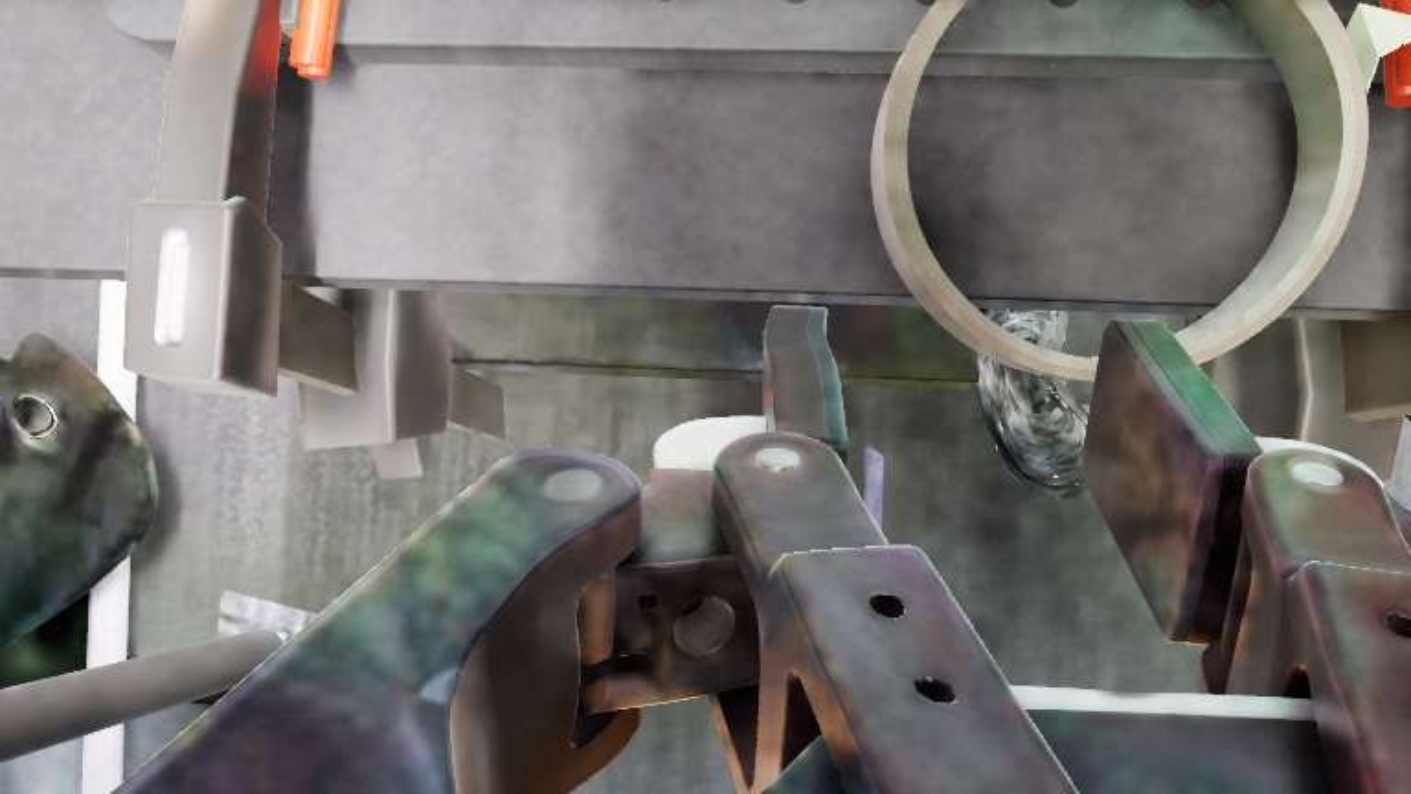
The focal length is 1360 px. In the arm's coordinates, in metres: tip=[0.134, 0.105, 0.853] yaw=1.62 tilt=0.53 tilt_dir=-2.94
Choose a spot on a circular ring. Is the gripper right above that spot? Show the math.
Circular ring: at (1299, 32)
Where the gripper would land: (834, 481)
Gap right in the image: about 0.064 m
Gap up in the image: about 0.069 m
Image right, in the arm's axes = (cos(yaw), sin(yaw)) = (cos(1.62), sin(1.62)) = (-0.049, 0.999)
Image up, in the arm's axes = (-sin(yaw), cos(yaw)) = (-0.999, -0.049)
Move = gap right * image right + gap up * image up = 0.064 * (-0.049, 0.999) + 0.069 * (-0.999, -0.049) = (-0.072, 0.061) m
Goal = tip + move = (0.134, 0.105) + (-0.072, 0.061) = (0.062, 0.166) m
Length of the move = sqrt((-0.072)^2 + 0.061^2) = 0.094 m
Lined up (within 0.02 m)? 0.094 >= 0.02, so no
